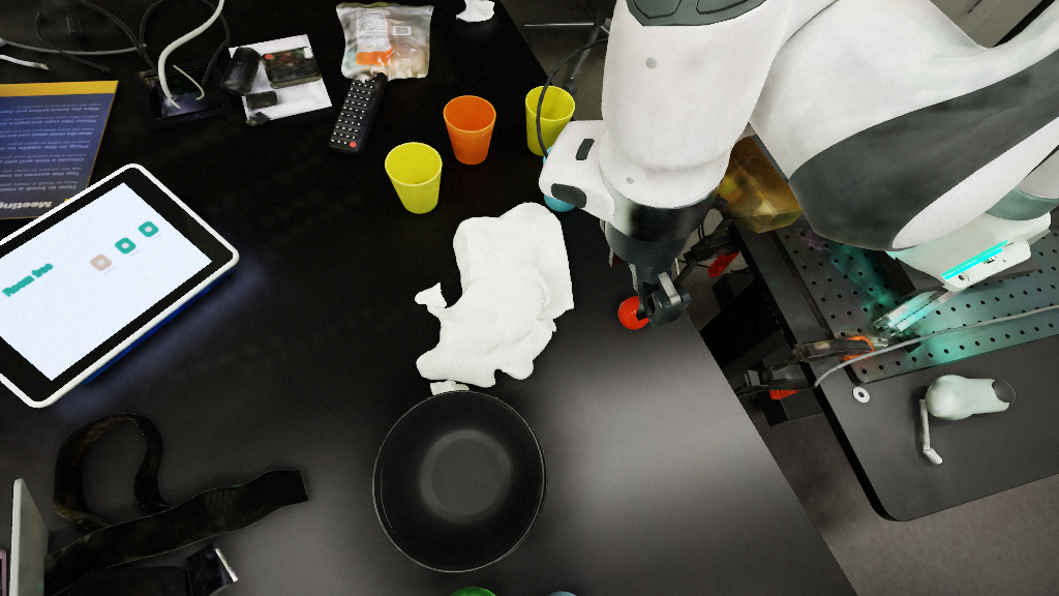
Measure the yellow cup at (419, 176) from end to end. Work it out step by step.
Real size ≈ 10.1 cm
Endpoints: (403, 143), (434, 206)
Size in pixels = √((434 - 403)² + (206 - 143)²) = 70 px
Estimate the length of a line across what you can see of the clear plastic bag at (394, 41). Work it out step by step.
Real size ≈ 14.9 cm
Endpoints: (345, 40), (429, 42)
Size in pixels = √((429 - 345)² + (42 - 40)²) = 84 px
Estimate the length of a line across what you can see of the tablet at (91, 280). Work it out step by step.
Real size ≈ 19.2 cm
Endpoints: (42, 215), (139, 343)
Size in pixels = √((139 - 42)² + (343 - 215)²) = 161 px
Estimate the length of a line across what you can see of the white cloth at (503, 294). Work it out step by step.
Real size ≈ 20.8 cm
Endpoints: (427, 306), (571, 285)
Size in pixels = √((571 - 427)² + (306 - 285)²) = 146 px
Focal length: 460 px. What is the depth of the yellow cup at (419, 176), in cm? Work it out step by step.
Distance from the camera = focal length · real size / size in pixels = 460 · 10.1 / 70 = 66.4 cm
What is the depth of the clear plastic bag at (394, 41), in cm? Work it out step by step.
Distance from the camera = focal length · real size / size in pixels = 460 · 14.9 / 84 = 81.6 cm
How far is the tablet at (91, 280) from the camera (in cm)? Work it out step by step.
Distance from the camera = focal length · real size / size in pixels = 460 · 19.2 / 161 = 54.9 cm
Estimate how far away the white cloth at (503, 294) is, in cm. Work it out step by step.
Distance from the camera = focal length · real size / size in pixels = 460 · 20.8 / 146 = 65.5 cm
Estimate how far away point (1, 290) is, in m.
0.537
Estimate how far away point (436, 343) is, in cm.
62.8
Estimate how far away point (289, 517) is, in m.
0.521
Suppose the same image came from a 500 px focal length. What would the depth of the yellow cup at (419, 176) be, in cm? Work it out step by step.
Distance from the camera = focal length · real size / size in pixels = 500 · 10.1 / 70 = 72.1 cm
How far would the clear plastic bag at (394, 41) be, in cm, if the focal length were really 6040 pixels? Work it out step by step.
Distance from the camera = focal length · real size / size in pixels = 6040 · 14.9 / 84 = 1071.4 cm
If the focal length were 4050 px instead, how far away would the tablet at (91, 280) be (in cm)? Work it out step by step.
Distance from the camera = focal length · real size / size in pixels = 4050 · 19.2 / 161 = 483.0 cm
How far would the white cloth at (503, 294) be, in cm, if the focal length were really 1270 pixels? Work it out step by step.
Distance from the camera = focal length · real size / size in pixels = 1270 · 20.8 / 146 = 180.9 cm
